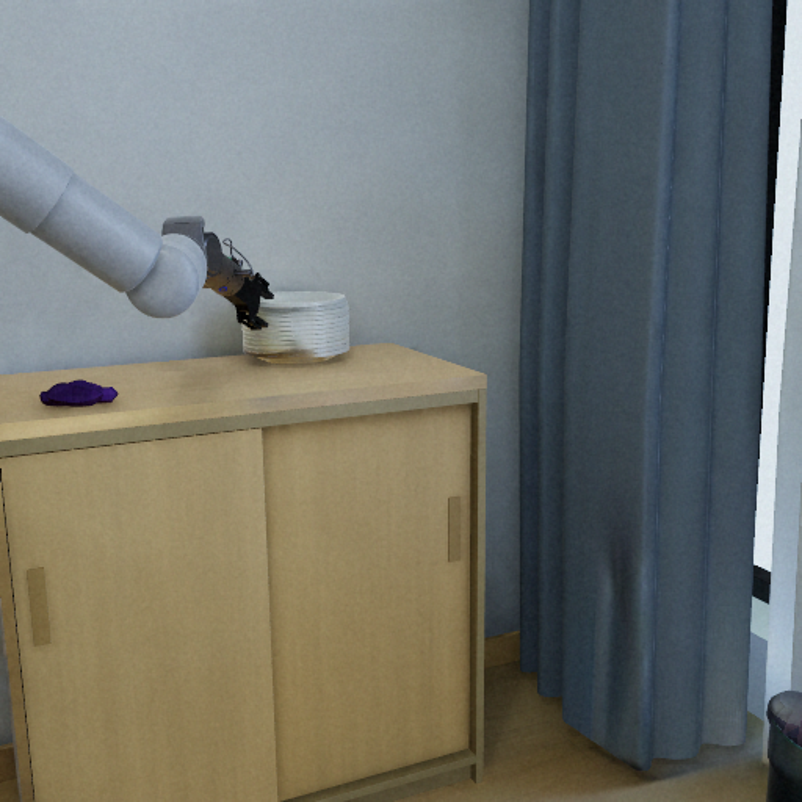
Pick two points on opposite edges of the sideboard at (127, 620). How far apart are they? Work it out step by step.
Physical size ≈ 38.1 cm
Endpoints: (17, 625), (269, 614)
Size in the image = √((269 − 17)² + (625 − 614)²) = 252 px
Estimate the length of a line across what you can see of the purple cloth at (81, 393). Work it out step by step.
Physical size ≈ 10.9 cm
Endpoints: (40, 393), (117, 393)
Size in the image = 117 − 40 = 77 px
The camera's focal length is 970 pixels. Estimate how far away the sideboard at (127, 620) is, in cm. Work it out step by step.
Distance from the camera = focal length × physical size / size in the image = 970 × 38.1 / 252 = 146.7 cm
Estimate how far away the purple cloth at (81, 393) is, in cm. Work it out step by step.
Distance from the camera = focal length × physical size / size in the image = 970 × 10.9 / 77 = 137.3 cm
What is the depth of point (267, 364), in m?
1.78
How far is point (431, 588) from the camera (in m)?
1.73
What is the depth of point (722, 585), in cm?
185.1
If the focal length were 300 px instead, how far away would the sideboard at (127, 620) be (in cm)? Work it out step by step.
Distance from the camera = focal length × physical size / size in the image = 300 × 38.1 / 252 = 45.4 cm
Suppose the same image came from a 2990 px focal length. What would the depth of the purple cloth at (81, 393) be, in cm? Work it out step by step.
Distance from the camera = focal length × physical size / size in the image = 2990 × 10.9 / 77 = 423.3 cm
